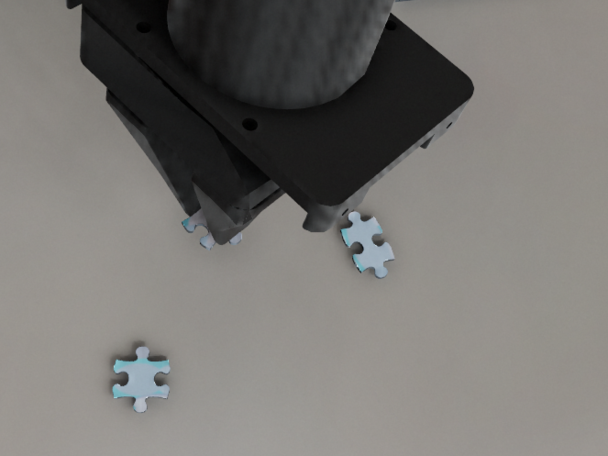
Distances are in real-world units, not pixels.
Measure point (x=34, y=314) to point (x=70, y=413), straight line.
around 41 mm

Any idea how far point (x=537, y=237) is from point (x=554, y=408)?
around 69 mm

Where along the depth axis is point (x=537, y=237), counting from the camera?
around 386 mm

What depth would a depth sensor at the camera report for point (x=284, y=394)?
around 353 mm

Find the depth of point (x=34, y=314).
around 356 mm

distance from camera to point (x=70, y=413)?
around 343 mm

